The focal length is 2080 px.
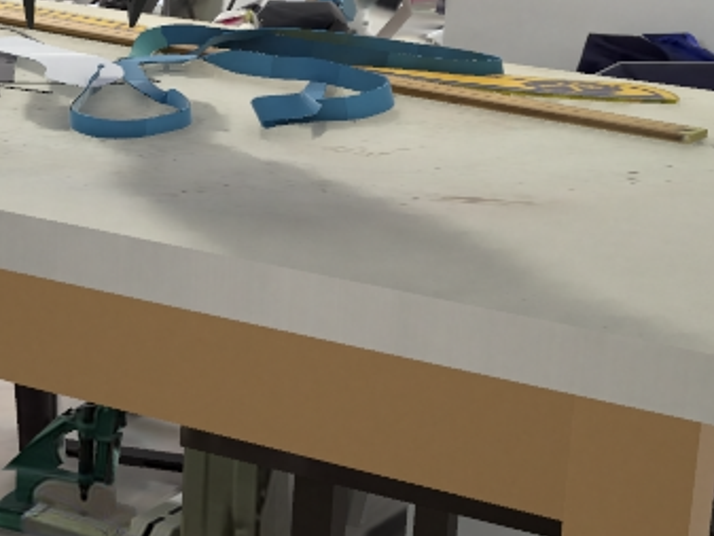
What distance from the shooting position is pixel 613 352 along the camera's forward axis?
88.5 cm

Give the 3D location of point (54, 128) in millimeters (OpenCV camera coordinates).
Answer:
(-176, -81, 1205)

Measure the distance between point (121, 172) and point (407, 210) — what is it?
0.159 m

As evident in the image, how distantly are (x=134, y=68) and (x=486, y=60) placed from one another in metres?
0.252

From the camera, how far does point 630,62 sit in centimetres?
266.6

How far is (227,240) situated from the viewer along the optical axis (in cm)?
99.0

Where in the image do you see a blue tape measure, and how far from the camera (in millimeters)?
(284, 49), 1433 millimeters

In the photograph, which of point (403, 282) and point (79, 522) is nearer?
point (403, 282)

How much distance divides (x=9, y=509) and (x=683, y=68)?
1205 mm

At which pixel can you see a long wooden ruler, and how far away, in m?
(418, 90), 1.350 m

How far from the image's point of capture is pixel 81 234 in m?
0.999

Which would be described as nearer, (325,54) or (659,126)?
(659,126)

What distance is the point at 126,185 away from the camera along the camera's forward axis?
1082 millimetres

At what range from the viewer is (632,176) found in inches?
46.11

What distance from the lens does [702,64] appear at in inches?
103.87

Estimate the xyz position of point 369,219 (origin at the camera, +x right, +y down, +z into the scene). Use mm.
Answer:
(6, -24, 1045)

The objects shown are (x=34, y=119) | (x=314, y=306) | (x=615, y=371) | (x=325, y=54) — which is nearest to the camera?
(x=615, y=371)

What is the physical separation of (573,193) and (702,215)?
0.232 ft

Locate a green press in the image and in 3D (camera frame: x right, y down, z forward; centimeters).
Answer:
(51, 494), at (-45.8, 34.1, 310.9)

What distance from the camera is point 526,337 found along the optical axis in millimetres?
903
